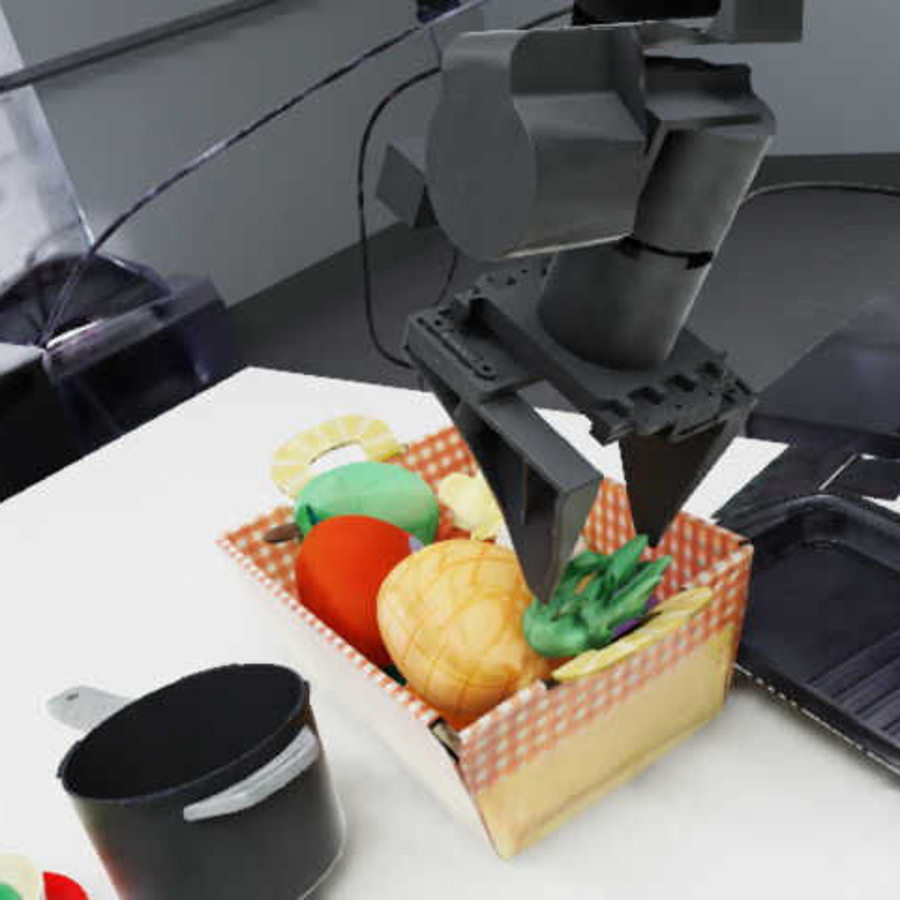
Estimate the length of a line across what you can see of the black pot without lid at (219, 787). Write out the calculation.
True size ≈ 11.1 cm
Edges: (73, 808), (329, 772)
Apparent size = √((329 − 73)² + (808 − 772)²) = 259 px
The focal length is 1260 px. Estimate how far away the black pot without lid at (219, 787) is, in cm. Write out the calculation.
Distance = focal length × true size ÷ apparent size = 1260 × 11.1 ÷ 259 = 54.0 cm
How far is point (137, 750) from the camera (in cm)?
62.1
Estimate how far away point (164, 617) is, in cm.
85.0
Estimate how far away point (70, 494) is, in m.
1.073
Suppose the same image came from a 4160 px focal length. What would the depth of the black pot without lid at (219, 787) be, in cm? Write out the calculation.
Distance = focal length × true size ÷ apparent size = 4160 × 11.1 ÷ 259 = 178.3 cm
